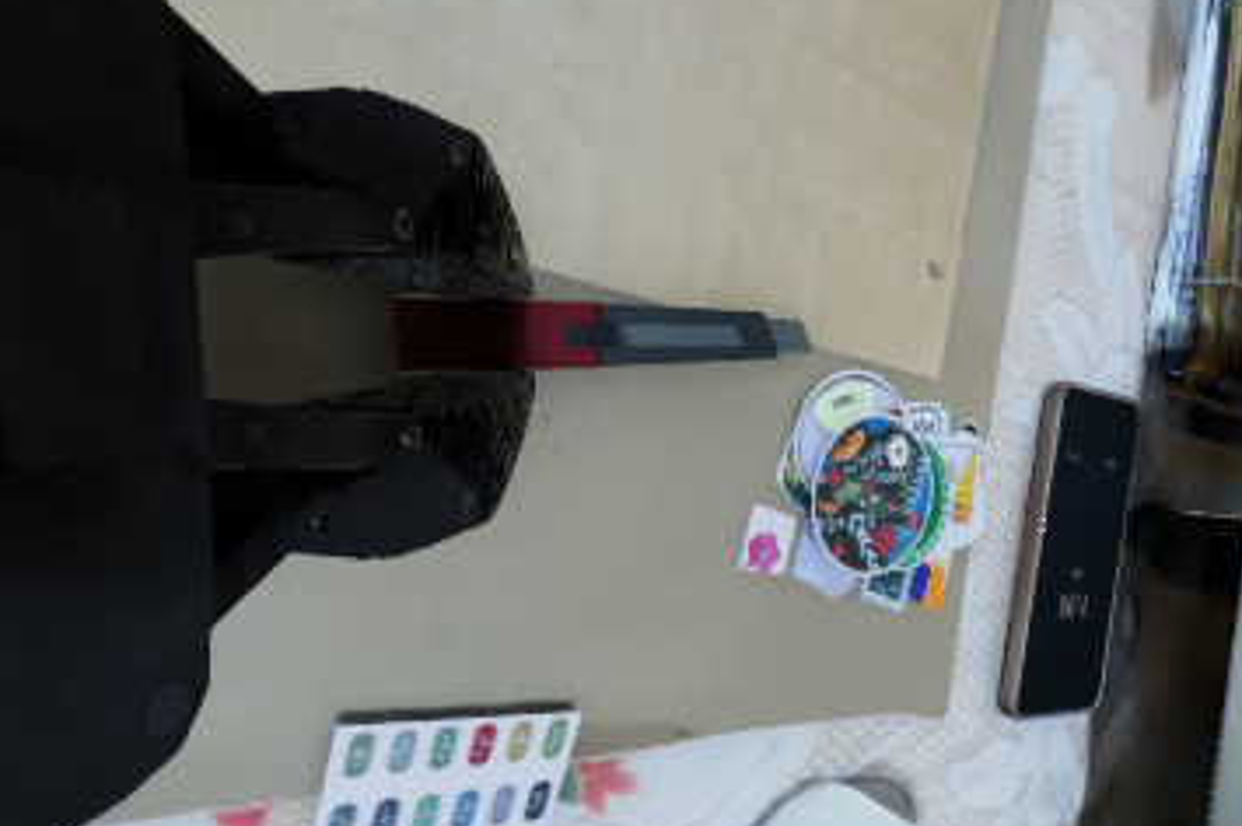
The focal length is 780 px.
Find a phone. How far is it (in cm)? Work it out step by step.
Location: (1058, 509)
Edge pixels: (1045, 717), (1095, 388)
Apparent span = sqrt((1095 - 1045)^2 + (717 - 388)^2) = 333 px
Real span: about 15.7 cm
Distance = focal length * real span / apparent span = 780 * 15.7 / 333 = 36.8 cm
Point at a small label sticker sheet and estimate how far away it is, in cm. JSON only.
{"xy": [386, 820], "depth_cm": 20.2}
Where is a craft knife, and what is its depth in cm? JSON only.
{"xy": [435, 334], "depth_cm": 18.5}
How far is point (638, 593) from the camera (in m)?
0.245
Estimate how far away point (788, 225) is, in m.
0.265
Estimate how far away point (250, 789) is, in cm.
18.7
